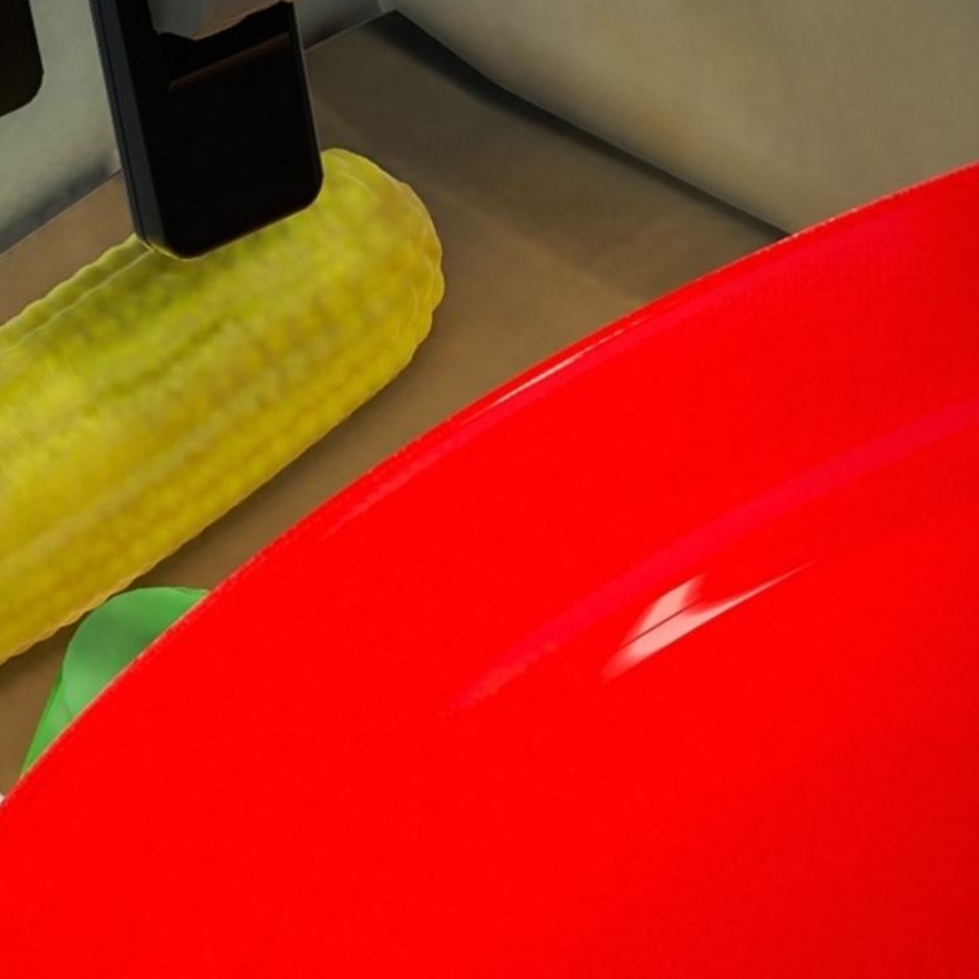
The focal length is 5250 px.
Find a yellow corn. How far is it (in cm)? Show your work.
Location: (8, 551)
Edge pixels: (28, 304), (196, 535)
Apparent span = √((196 − 28)² + (535 − 304)²) = 286 px
True span ≈ 3.2 cm
Distance = focal length × true span ÷ apparent span = 5250 × 3.2 ÷ 286 = 58.7 cm
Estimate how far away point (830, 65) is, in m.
0.572
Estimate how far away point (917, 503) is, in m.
0.368
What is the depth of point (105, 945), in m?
0.341
